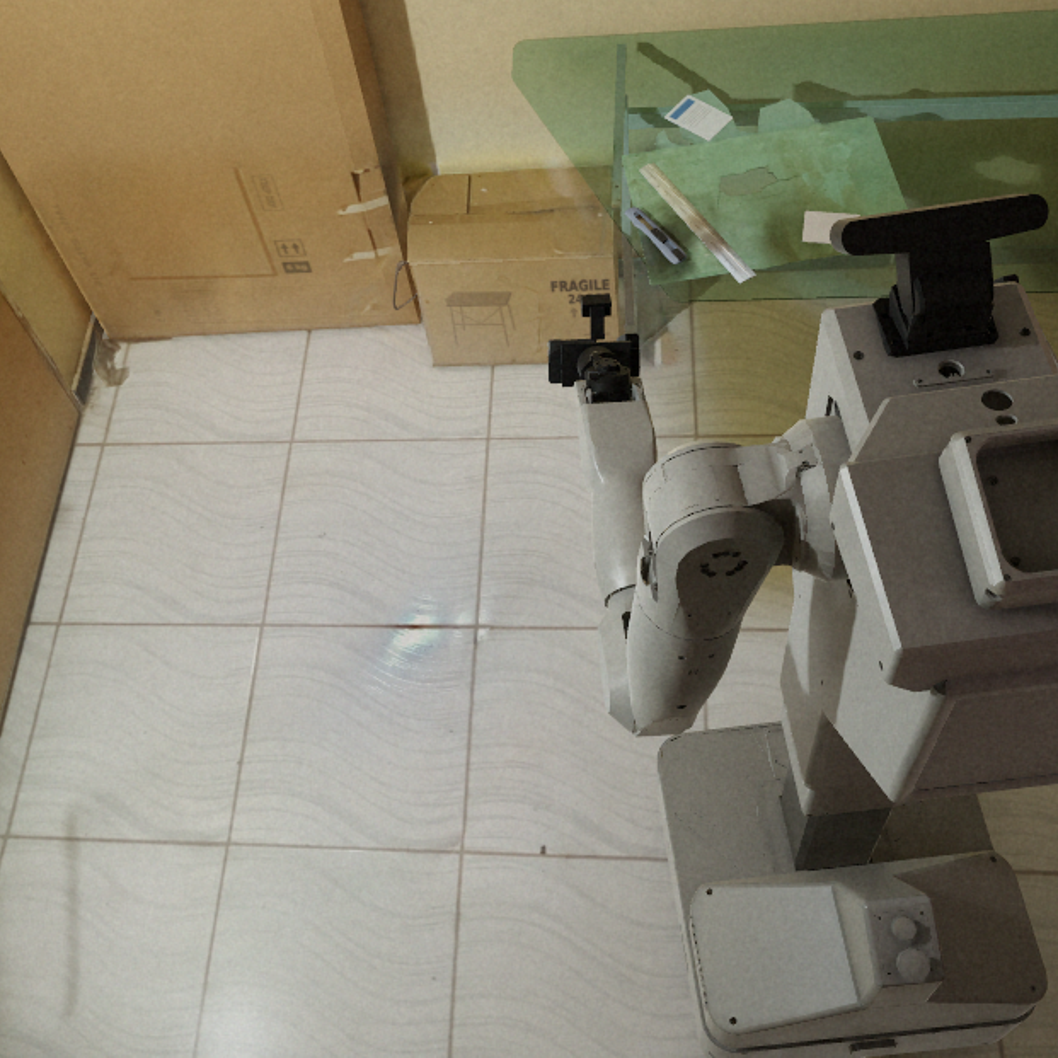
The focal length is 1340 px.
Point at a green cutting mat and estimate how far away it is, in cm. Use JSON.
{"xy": [823, 154], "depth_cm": 231.5}
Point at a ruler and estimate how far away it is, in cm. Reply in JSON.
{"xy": [699, 224], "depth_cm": 226.3}
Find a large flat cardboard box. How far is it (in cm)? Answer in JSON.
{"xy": [167, 135], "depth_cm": 266.6}
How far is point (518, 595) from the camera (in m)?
2.745
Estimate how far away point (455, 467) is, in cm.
293.6
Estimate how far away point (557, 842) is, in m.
2.459
